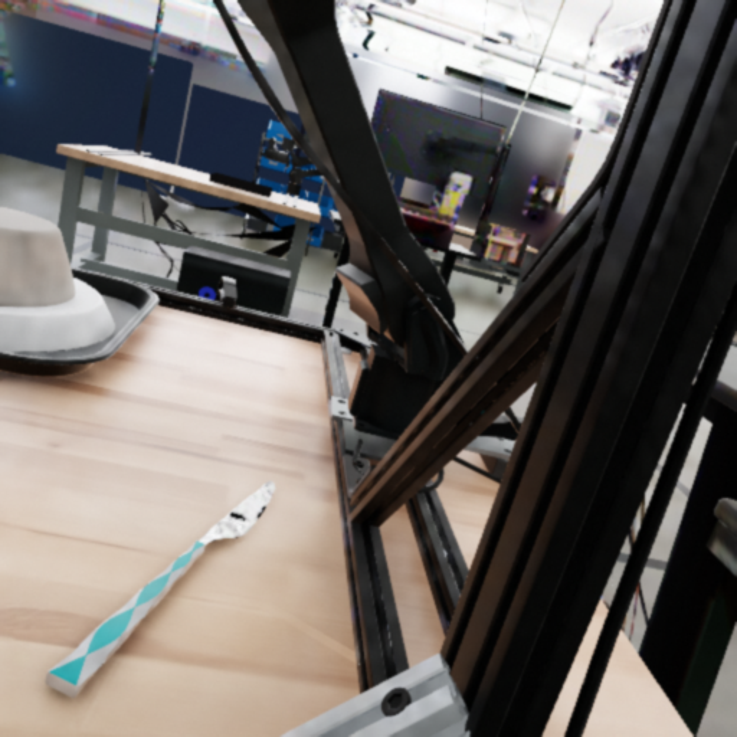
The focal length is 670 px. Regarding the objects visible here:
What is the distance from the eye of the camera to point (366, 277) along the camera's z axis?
49.1 centimetres

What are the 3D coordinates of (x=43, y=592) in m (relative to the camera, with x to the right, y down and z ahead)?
(-0.160, 0.110, 0.329)

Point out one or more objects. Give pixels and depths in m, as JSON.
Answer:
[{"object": "white plate", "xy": [36, 323], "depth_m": 0.608}, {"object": "black tray", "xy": [125, 304], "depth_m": 0.828}, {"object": "knife", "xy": [249, 511], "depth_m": 0.446}]

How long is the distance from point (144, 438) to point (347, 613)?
22.6 cm

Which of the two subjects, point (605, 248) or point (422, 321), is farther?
point (422, 321)

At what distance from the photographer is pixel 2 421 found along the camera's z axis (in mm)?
478

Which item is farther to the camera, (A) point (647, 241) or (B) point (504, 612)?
(B) point (504, 612)

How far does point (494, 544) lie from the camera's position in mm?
206

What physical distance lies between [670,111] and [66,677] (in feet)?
0.971

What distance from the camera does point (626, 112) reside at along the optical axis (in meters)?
0.178

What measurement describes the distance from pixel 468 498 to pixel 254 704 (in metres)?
0.303

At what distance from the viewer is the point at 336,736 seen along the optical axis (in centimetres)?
19.8

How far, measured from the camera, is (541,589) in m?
0.171

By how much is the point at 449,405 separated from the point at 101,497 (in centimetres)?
25.7

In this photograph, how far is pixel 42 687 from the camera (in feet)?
0.909

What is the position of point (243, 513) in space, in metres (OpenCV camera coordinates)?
(-0.082, 0.096, 0.441)

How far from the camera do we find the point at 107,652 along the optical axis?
0.967ft

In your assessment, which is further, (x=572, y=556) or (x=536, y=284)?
(x=536, y=284)
